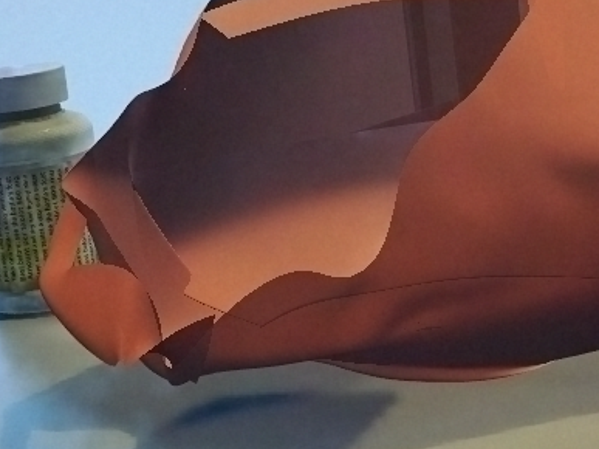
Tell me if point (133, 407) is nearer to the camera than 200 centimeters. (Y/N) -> Y
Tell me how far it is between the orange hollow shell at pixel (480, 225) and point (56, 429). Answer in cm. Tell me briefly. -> Going straight from the orange hollow shell at pixel (480, 225) to point (56, 429) covers 15.9 centimeters.
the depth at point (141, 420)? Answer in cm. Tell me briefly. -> The distance from the camera to point (141, 420) is 69.1 centimeters.
